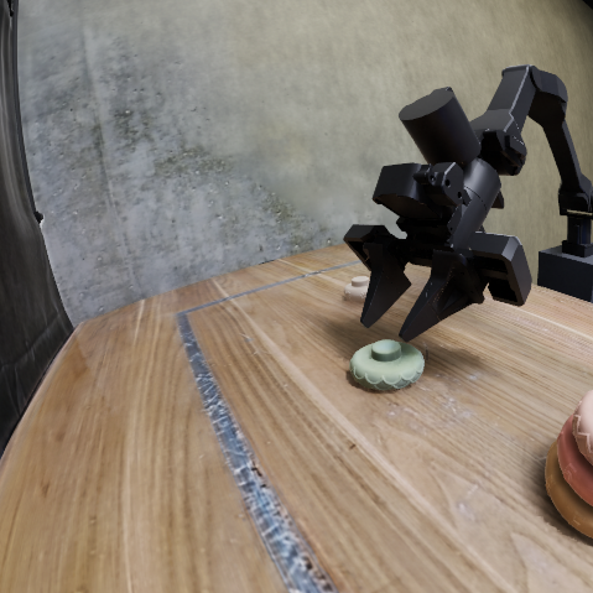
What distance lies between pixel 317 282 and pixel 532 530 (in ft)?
1.689

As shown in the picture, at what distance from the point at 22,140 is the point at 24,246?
308mm

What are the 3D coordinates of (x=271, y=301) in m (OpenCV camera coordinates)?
(-0.039, 0.008, 0.554)

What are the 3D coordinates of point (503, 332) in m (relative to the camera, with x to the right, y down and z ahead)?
(0.221, 0.031, 0.328)

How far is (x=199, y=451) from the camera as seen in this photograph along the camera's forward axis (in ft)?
0.782

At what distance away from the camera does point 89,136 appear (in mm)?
655

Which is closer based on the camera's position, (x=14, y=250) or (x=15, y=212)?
(x=14, y=250)

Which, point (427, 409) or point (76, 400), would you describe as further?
point (76, 400)

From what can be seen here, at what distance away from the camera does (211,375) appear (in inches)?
13.86

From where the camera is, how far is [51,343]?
1.768 ft

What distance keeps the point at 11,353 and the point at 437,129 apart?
0.571m

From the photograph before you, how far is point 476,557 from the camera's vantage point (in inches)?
4.66

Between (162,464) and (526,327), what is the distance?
1.259 feet

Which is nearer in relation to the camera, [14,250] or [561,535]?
[561,535]

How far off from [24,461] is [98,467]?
0.369ft

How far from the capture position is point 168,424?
0.915 ft

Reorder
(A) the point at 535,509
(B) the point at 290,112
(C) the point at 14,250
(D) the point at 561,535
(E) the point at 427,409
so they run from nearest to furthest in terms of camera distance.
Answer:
(D) the point at 561,535 < (A) the point at 535,509 < (E) the point at 427,409 < (C) the point at 14,250 < (B) the point at 290,112

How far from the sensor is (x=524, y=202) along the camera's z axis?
3.997ft

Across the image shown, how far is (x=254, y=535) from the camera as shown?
0.160 meters

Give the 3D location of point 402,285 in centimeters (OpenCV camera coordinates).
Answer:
(10.3, -1.3, 32.9)

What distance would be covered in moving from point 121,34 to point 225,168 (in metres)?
0.463

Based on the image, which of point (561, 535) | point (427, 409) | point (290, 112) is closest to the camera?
point (561, 535)

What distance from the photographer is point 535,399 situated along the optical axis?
218mm
